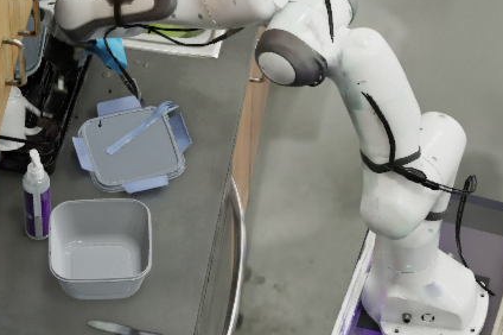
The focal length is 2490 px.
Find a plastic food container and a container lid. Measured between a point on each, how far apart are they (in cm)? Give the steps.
Plastic food container: at (80, 251), depth ≈ 437.7 cm
Container lid: at (161, 137), depth ≈ 454.0 cm
Offset in the image plane ≈ 23.8 cm
Depth offset = 454.0 − 437.7 = 16.3 cm
Total distance = √(offset in the image plane² + depth offset²) = √(23.8² + 16.3²) = 28.8 cm
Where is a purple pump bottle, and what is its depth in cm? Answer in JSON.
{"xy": [40, 200], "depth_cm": 430.8}
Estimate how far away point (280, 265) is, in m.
5.447
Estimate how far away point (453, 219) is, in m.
4.541
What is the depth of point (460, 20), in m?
5.945
